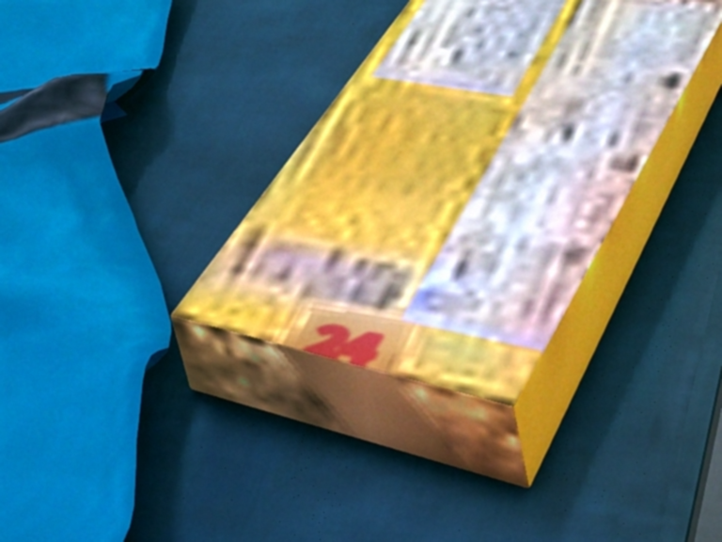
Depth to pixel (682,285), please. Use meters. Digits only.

0.403

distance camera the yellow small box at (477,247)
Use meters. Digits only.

0.382

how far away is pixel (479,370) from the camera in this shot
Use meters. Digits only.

0.355

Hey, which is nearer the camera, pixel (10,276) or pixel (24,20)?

pixel (10,276)

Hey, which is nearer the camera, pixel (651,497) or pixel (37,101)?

pixel (651,497)

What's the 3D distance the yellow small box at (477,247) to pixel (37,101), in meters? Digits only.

0.119

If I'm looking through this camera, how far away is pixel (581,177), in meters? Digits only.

0.397

